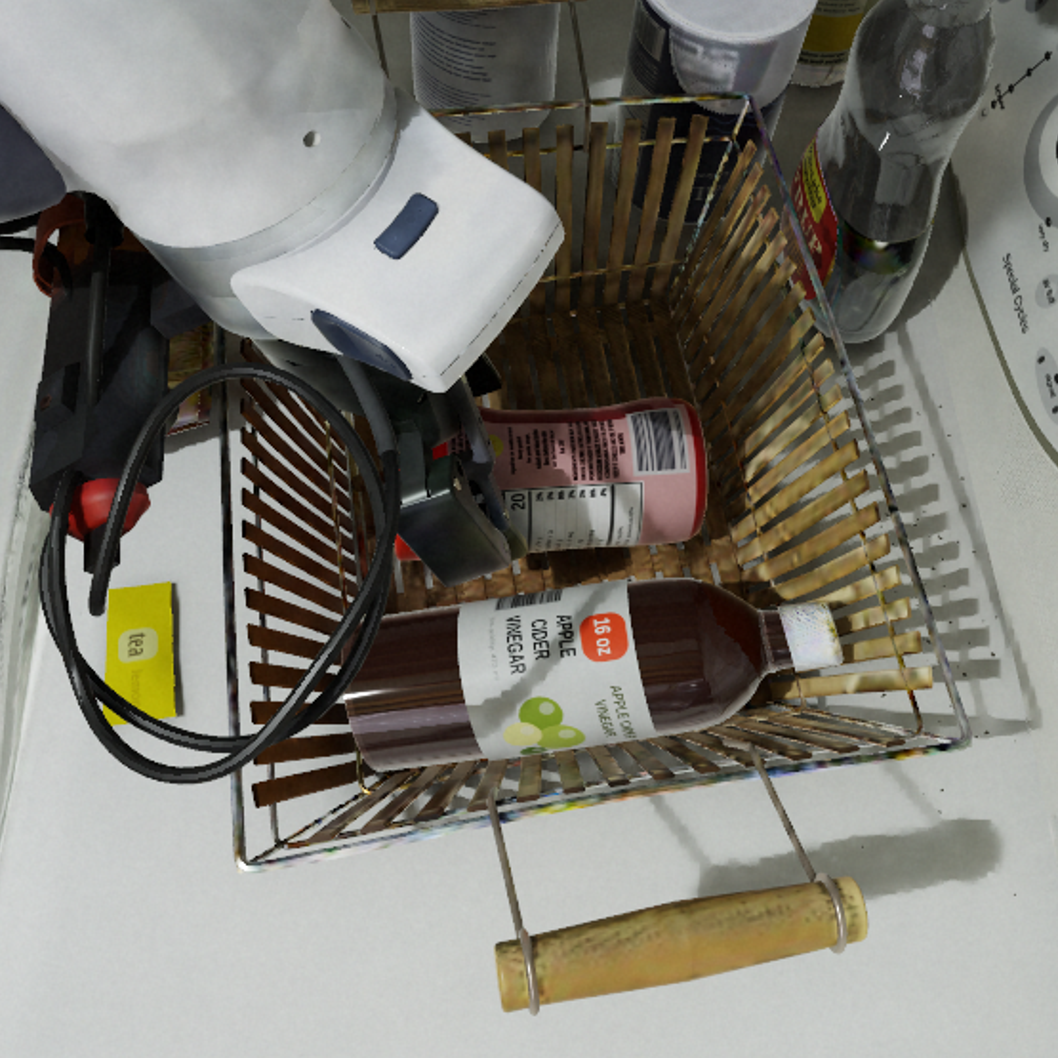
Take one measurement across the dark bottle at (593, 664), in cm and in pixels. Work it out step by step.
True span: about 16.9 cm
Edge pixels: (345, 702), (785, 636)
Span in the image = sqrt((785 - 345)^2 + (702 - 636)^2) = 445 px
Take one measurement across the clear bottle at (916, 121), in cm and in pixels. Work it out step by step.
True span: about 5.7 cm
Edge pixels: (841, 93), (958, 137)
Span in the image = sqrt((958 - 841)^2 + (137 - 93)^2) = 125 px
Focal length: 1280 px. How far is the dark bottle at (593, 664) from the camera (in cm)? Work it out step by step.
Depth = focal length * true span / span in the image = 1280 * 16.9 / 445 = 48.6 cm
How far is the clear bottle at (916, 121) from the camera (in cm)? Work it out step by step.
Depth = focal length * true span / span in the image = 1280 * 5.7 / 125 = 58.4 cm
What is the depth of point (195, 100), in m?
0.306
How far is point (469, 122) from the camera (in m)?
0.699
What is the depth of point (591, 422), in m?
0.541
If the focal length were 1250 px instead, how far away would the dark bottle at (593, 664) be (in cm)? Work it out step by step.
Depth = focal length * true span / span in the image = 1250 * 16.9 / 445 = 47.5 cm
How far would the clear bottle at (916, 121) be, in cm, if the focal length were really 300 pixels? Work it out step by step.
Depth = focal length * true span / span in the image = 300 * 5.7 / 125 = 13.7 cm
